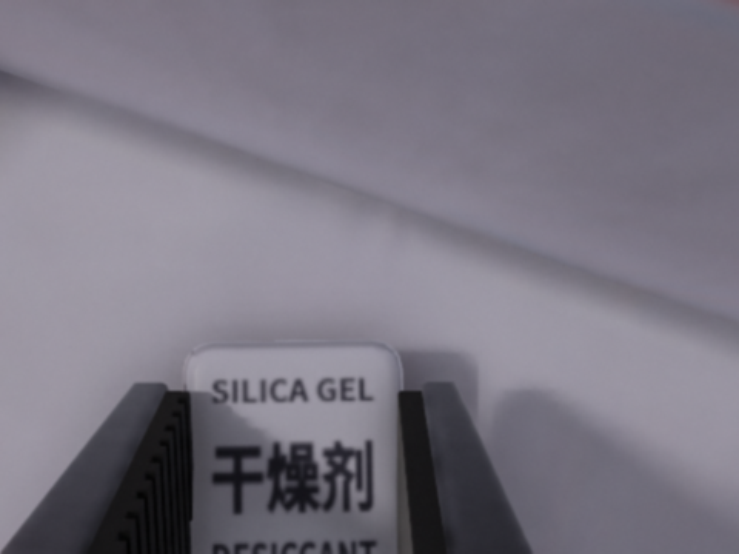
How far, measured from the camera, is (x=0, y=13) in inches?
5.20

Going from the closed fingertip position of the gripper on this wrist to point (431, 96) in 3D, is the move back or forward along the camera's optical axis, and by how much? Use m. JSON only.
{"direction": "back", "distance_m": 0.027}

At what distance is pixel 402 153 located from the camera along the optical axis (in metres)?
0.133

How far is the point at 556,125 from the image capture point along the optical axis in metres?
0.104

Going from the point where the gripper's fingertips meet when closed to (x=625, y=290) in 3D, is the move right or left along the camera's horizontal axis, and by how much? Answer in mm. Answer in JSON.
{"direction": "right", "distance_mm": 49}

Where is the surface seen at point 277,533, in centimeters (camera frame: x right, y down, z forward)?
(-1.2, 3.2, 13.5)

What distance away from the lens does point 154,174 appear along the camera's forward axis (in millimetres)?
164

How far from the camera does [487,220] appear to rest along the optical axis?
0.501 ft

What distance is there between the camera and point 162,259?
0.535 ft

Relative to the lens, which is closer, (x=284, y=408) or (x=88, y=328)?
(x=284, y=408)

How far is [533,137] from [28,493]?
0.095 m

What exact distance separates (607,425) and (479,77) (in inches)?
3.14

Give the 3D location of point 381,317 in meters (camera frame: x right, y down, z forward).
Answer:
(0.002, 0.006, 0.163)

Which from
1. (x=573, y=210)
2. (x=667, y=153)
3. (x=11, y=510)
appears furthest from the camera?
(x=11, y=510)

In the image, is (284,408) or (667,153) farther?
(284,408)

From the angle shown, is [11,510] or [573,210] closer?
[573,210]

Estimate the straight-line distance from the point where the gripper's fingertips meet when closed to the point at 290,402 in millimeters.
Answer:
8

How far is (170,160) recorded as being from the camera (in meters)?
0.165

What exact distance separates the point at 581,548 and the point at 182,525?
0.211 feet

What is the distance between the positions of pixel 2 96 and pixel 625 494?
0.113 metres

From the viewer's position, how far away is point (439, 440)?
0.116 m

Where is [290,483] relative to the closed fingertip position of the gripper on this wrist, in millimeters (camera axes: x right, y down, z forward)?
(-1, 2, 1)

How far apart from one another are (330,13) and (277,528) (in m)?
0.068

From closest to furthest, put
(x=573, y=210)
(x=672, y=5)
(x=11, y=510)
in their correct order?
(x=672, y=5) < (x=573, y=210) < (x=11, y=510)

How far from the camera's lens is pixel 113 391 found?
0.161 meters

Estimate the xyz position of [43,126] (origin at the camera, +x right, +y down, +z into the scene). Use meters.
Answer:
(-0.050, -0.023, 0.165)

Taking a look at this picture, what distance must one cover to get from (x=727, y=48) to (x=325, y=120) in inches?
2.42
